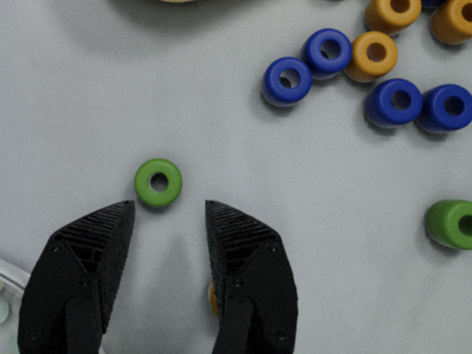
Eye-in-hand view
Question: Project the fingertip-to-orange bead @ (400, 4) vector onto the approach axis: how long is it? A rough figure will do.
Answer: 0.07 m.

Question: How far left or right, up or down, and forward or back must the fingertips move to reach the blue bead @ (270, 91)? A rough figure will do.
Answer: Right: 0.06 m, up: 0.05 m, forward: 0.04 m.

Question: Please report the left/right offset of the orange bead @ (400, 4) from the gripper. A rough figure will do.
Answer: Right: 0.14 m.

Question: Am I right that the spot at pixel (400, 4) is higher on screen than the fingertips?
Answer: Yes.

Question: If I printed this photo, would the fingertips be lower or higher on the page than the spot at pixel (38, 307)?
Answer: Higher.

